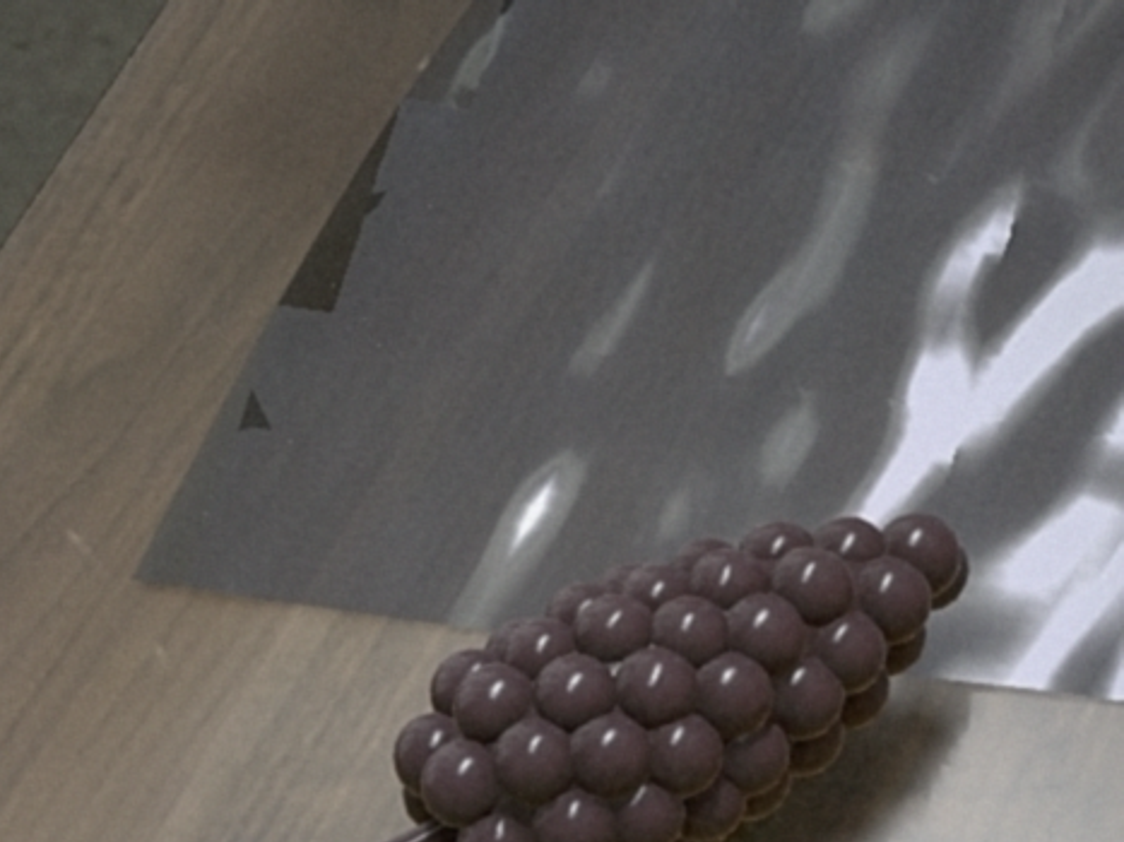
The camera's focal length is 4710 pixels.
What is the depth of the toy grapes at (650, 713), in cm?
95.5
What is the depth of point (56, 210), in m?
1.086
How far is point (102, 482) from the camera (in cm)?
104.4
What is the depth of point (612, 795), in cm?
93.0
